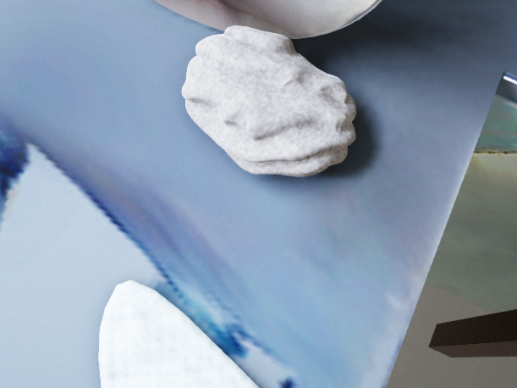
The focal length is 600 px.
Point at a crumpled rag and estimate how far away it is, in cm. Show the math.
Position in the image: (246, 96)
Opposite edges: (195, 48), (340, 162)
Apparent span = sqrt((340 - 195)^2 + (162 - 48)^2) = 184 px
Real span: about 13.3 cm
Depth = focal length * real span / apparent span = 600 * 13.3 / 184 = 43.4 cm
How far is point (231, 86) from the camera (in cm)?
41.3
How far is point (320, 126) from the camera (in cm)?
41.8
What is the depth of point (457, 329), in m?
1.08
